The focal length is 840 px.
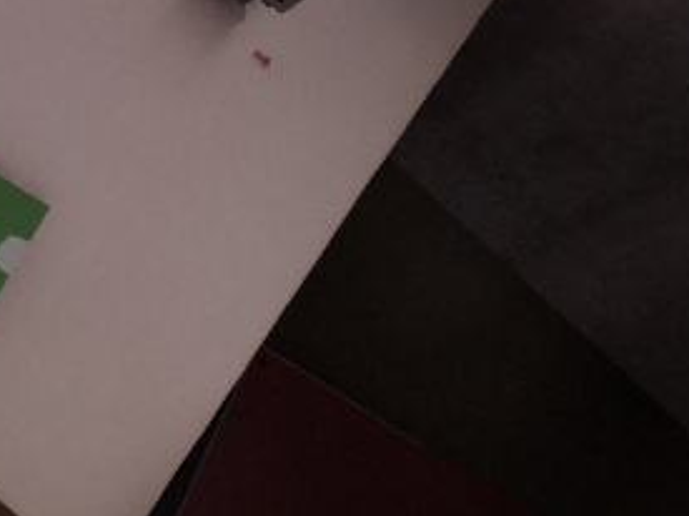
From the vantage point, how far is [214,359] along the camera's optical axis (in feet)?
1.857

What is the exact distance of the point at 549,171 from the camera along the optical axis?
5.259 ft

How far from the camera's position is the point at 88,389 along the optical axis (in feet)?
1.699

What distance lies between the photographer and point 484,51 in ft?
4.754

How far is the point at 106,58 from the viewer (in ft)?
1.848

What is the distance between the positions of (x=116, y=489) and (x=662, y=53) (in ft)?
3.514

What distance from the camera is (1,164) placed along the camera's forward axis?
1.676 feet

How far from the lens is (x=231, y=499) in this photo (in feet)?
3.756

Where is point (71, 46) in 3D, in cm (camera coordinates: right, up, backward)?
(-18.9, 14.7, -55.1)

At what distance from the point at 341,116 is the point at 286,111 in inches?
1.83

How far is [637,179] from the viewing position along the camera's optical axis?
1.525 m

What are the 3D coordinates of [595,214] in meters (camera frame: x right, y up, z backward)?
(0.413, 0.086, -1.636)

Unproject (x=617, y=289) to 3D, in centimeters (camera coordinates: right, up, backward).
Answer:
(47.8, -4.8, -177.0)

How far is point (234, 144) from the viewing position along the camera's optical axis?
60.4 cm

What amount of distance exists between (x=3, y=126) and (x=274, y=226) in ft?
0.668
